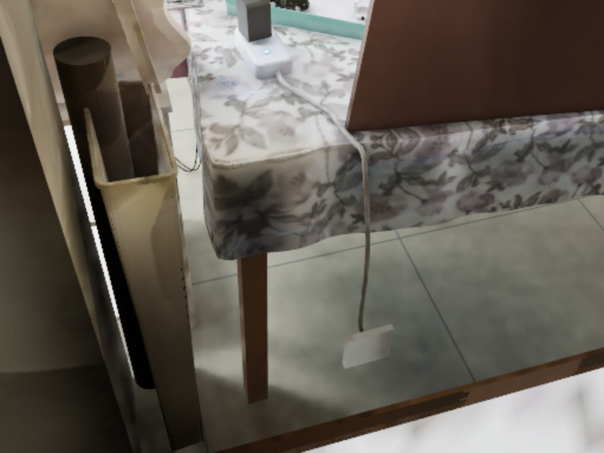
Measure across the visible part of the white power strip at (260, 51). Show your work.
Physical size ≈ 6.7 cm
Edge pixels: (245, 61), (281, 40)
Size in pixels = √((281 - 245)² + (61 - 40)²) = 42 px
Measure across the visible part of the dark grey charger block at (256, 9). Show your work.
Physical size ≈ 5.3 cm
Edge pixels: (237, 11), (270, 8)
Size in pixels = √((270 - 237)² + (11 - 8)²) = 33 px
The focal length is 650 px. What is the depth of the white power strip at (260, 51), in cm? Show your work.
Distance from the camera = focal length · physical size / size in pixels = 650 · 6.7 / 42 = 103.7 cm
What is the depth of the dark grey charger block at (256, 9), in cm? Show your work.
Distance from the camera = focal length · physical size / size in pixels = 650 · 5.3 / 33 = 104.4 cm
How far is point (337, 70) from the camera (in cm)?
104.0
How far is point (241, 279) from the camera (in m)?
1.103
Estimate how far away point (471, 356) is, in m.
1.534
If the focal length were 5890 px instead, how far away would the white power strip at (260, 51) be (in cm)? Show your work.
Distance from the camera = focal length · physical size / size in pixels = 5890 · 6.7 / 42 = 939.6 cm
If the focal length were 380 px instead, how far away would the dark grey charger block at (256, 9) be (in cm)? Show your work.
Distance from the camera = focal length · physical size / size in pixels = 380 · 5.3 / 33 = 61.0 cm
